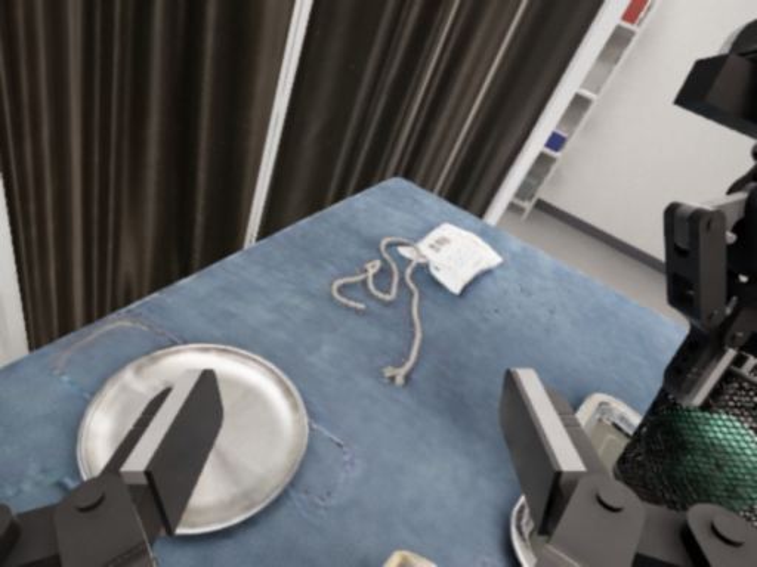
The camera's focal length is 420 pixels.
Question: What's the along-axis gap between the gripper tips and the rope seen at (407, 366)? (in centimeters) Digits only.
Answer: 21

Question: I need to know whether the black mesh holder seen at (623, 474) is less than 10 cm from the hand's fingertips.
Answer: no

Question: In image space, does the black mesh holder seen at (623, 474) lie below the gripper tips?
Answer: yes

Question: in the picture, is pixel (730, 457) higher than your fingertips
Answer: no

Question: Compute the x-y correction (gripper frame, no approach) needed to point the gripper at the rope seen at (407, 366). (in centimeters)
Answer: right: 3 and down: 16

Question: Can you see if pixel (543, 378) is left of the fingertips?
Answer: no

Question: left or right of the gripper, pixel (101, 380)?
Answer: left

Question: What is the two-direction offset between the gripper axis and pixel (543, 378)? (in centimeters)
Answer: right: 19 and down: 22

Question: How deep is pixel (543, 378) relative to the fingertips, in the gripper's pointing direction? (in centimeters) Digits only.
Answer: 26

